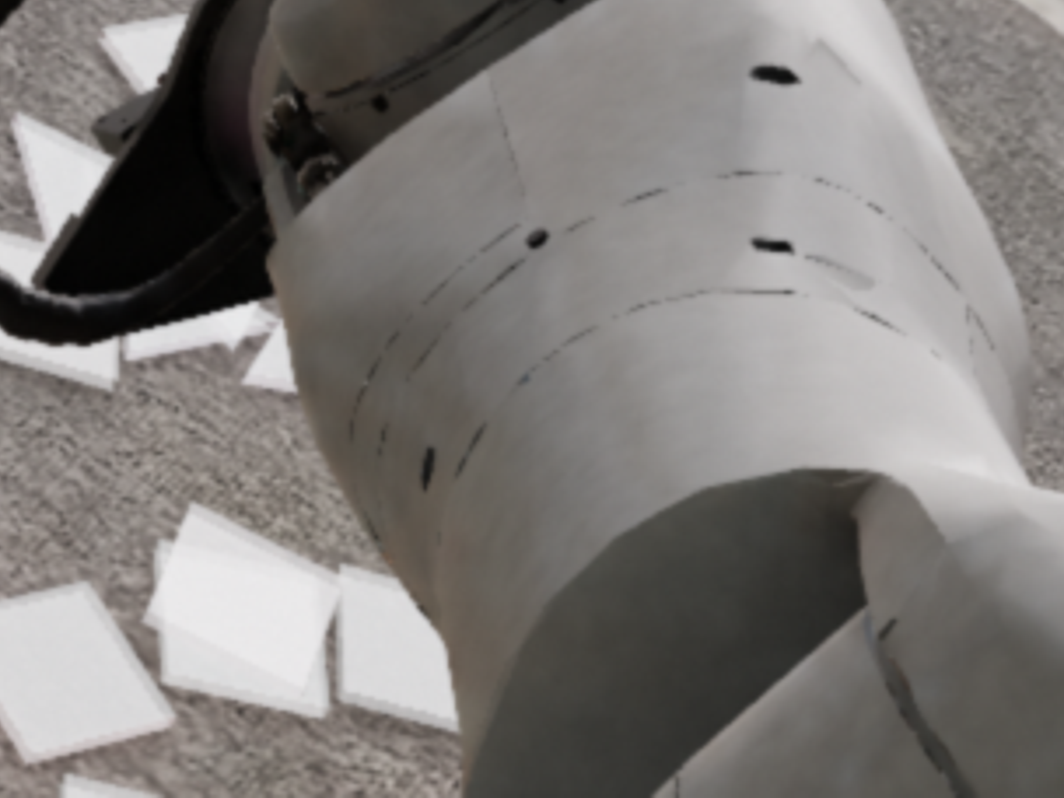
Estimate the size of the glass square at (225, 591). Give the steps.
Actual span ≈ 5.0 cm
Edges: (165, 561), (323, 640)
Span in pixels = sqrt((323 - 165)^2 + (640 - 561)^2) = 177 px
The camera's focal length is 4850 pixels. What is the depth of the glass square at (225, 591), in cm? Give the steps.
Depth = focal length * actual span / span in pixels = 4850 * 5.0 / 177 = 137.0 cm
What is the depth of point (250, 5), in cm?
97.2
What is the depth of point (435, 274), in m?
0.710
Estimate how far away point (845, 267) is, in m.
0.670
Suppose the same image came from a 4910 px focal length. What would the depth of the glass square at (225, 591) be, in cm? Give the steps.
Depth = focal length * actual span / span in pixels = 4910 * 5.0 / 177 = 138.7 cm
